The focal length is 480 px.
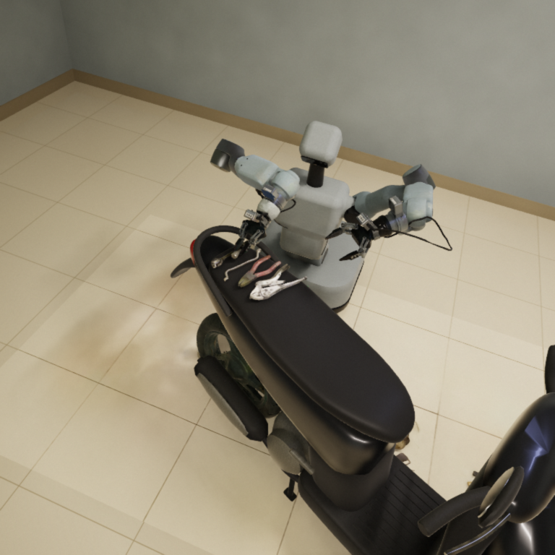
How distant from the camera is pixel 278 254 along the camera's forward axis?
2.542 meters

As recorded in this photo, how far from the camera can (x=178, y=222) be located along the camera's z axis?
3.038 metres

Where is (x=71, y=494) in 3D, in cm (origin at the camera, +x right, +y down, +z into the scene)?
(-78.5, 82.9, 183.7)

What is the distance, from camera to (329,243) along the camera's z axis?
264.8 cm

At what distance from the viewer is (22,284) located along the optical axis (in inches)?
100.06

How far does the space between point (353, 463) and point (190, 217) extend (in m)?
2.061

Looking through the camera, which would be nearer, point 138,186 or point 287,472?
point 287,472

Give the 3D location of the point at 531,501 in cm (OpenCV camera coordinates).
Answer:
(50.7, 44.8, 96.0)

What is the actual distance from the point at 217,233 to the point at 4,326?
126.7 centimetres

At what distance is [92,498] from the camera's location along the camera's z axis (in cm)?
183.6

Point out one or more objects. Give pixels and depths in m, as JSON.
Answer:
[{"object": "silver locking pliers", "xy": [274, 289], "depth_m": 1.533}, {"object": "black motorcycle", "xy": [358, 437], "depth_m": 1.382}, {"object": "red-handled pliers", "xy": [247, 277], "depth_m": 1.551}]

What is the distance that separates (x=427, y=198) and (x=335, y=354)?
58.8 centimetres

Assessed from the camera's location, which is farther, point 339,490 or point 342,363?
point 339,490

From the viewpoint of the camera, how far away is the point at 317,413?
4.684ft

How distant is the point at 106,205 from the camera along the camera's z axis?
3.079 metres

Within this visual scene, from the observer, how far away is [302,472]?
168.8 cm

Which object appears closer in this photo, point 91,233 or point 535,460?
point 535,460

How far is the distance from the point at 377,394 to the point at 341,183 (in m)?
1.049
